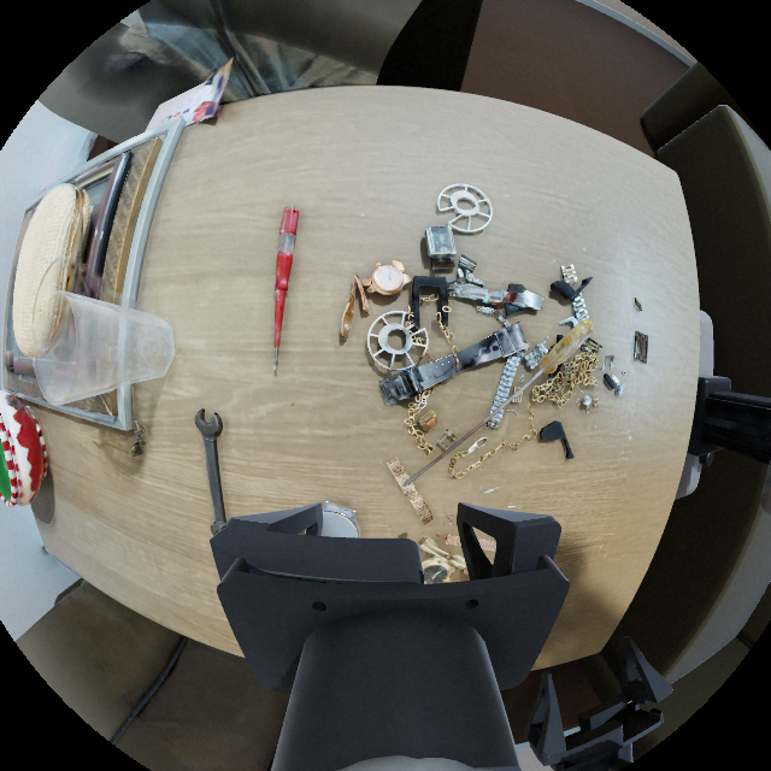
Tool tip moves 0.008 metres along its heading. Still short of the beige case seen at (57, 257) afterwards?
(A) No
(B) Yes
B
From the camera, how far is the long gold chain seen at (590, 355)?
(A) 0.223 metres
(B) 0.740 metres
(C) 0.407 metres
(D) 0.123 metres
A
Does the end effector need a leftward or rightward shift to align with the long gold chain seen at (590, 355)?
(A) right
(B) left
A
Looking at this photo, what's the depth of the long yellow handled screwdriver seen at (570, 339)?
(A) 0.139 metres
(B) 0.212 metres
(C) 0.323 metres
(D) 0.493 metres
B
